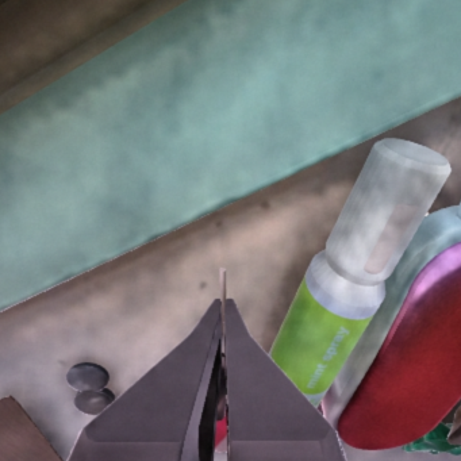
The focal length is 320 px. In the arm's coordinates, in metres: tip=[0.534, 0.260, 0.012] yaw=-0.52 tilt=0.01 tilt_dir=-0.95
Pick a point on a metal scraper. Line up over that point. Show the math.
Metal scraper: pixel (7, 442)
Where the gripper would land: (225, 283)
Gap right in the image ~ -0.125 m
Gap up in the image ~ -0.103 m
Image right, in the arm's axes = (cos(yaw), sin(yaw)) = (cos(-0.52), sin(-0.52)) = (0.868, -0.497)
Image up, in the arm's axes = (-sin(yaw), cos(yaw)) = (0.497, 0.868)
Move = gap right * image right + gap up * image up = -0.125 * (0.868, -0.497) + (-0.103) * (0.497, 0.868) = (-0.160, -0.027) m
New position = tip + move = (0.534, 0.260) + (-0.160, -0.027) = (0.374, 0.233) m
Distance to move = sqrt((-0.160)**2 + (-0.027)**2) = 0.162 m
Lined up before moving (within 0.02 m)? 0.162 >= 0.02, so no
